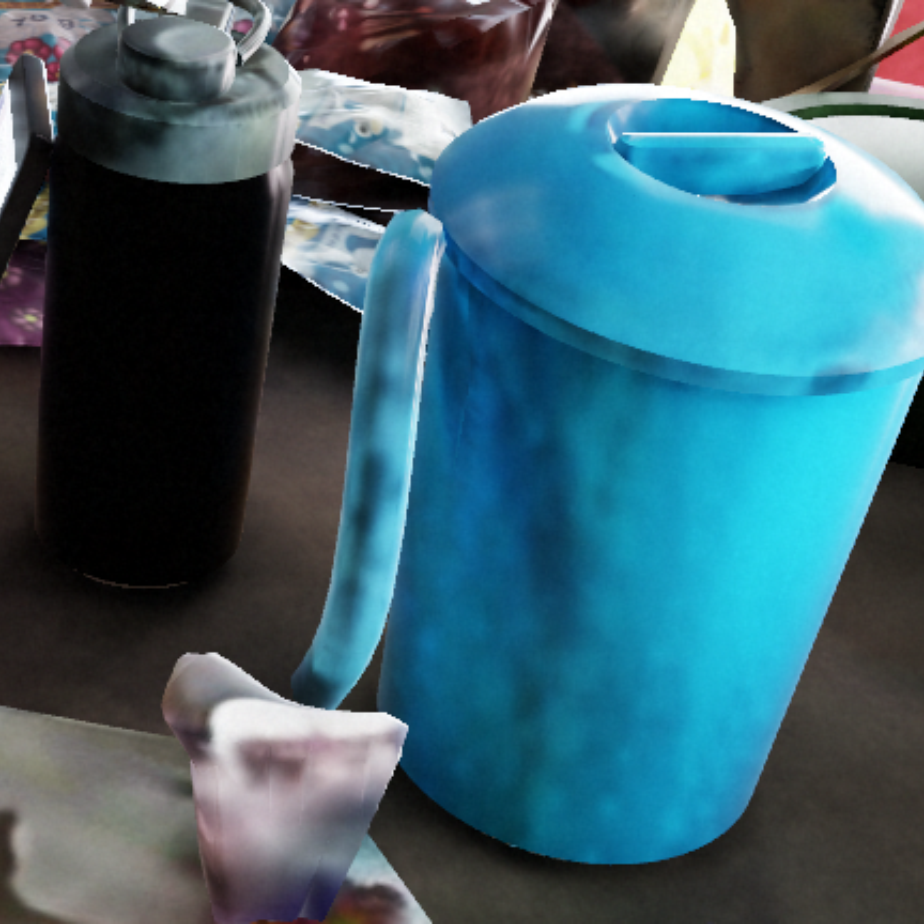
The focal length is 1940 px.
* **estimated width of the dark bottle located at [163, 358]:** 7.1 cm.
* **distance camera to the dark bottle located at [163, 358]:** 58.4 cm.
